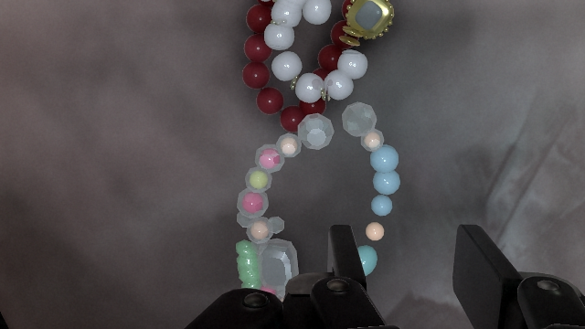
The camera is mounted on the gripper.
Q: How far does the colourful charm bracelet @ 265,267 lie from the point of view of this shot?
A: about 21.9 cm
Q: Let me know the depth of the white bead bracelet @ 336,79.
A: about 19.1 cm
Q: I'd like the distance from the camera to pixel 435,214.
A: about 22.5 cm
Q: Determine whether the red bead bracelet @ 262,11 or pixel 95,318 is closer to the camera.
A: the red bead bracelet @ 262,11
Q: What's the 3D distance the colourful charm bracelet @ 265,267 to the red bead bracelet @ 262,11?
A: about 9.6 cm
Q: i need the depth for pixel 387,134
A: about 21.5 cm
